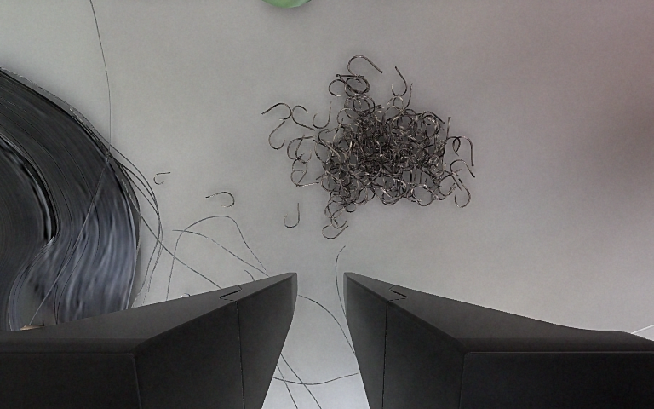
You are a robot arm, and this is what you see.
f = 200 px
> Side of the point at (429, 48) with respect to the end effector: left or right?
right
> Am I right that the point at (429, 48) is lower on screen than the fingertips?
no
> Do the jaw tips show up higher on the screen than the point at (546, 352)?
yes
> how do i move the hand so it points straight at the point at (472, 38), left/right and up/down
85 millimeters to the right, 125 millimeters up
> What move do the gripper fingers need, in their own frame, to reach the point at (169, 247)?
93 millimeters to the left, 5 millimeters up, 30 millimeters forward
